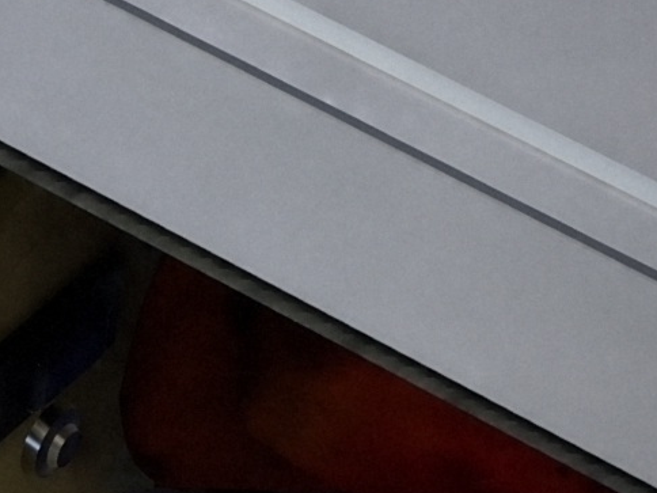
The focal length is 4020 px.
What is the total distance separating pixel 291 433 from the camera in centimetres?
37.5

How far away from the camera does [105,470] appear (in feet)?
1.46

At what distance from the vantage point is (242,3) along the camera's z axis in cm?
24.8

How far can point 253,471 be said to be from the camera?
0.40m

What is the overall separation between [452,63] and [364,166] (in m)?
0.01

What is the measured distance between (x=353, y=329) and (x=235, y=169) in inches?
0.51

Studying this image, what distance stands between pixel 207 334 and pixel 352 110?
0.15 m

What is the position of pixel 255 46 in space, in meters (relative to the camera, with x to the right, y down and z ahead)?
(-0.004, -0.012, 0.249)

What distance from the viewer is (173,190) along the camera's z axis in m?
0.26

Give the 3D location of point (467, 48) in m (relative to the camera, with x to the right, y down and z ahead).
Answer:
(0.008, -0.012, 0.239)

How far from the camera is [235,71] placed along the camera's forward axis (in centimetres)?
25.1

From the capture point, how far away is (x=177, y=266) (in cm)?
39.6

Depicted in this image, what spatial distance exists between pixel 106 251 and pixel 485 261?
176 millimetres

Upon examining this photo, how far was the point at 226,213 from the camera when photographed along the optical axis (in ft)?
0.85

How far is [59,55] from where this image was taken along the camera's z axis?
0.850 feet

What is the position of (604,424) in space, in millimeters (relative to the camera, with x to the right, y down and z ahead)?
(17, 11, 248)
